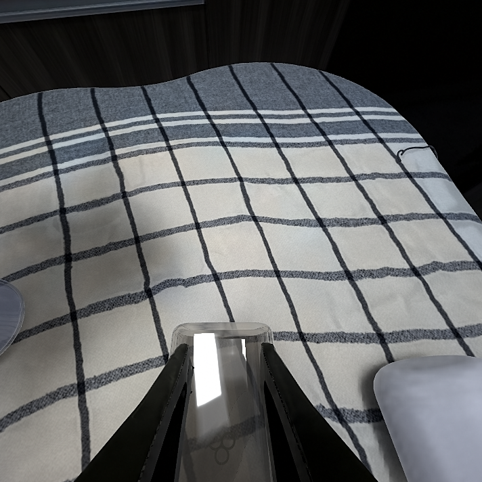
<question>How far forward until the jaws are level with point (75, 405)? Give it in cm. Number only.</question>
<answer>1.3</answer>
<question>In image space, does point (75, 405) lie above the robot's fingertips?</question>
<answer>no</answer>
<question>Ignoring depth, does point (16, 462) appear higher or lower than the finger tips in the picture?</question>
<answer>lower</answer>
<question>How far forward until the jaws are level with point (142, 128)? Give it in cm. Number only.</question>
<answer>22.6</answer>
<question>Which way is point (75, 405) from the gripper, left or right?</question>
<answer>left</answer>
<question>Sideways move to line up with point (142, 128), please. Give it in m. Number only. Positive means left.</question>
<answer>0.096</answer>
